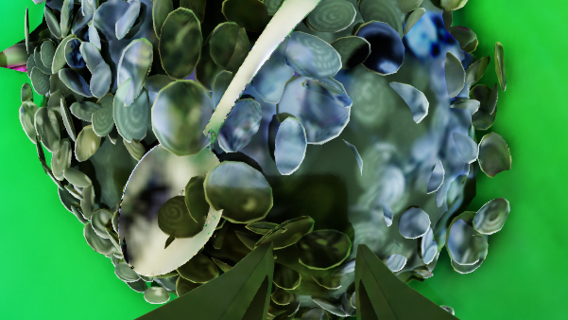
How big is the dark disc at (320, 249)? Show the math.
Physical span ≈ 2.2 cm
Opposite edges: (300, 253), (351, 245)
Span in the image = √((351 − 300)² + (253 − 245)²) = 52 px
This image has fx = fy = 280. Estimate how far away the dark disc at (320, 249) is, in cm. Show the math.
Distance from the camera = focal length × physical span ÷ span in the image = 280 × 2.2 ÷ 52 = 11.8 cm
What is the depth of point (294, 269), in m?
0.122
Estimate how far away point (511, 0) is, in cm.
9.0
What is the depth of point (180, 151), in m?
0.090
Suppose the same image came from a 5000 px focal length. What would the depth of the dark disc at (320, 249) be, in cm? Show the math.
Distance from the camera = focal length × physical span ÷ span in the image = 5000 × 2.2 ÷ 52 = 211.5 cm
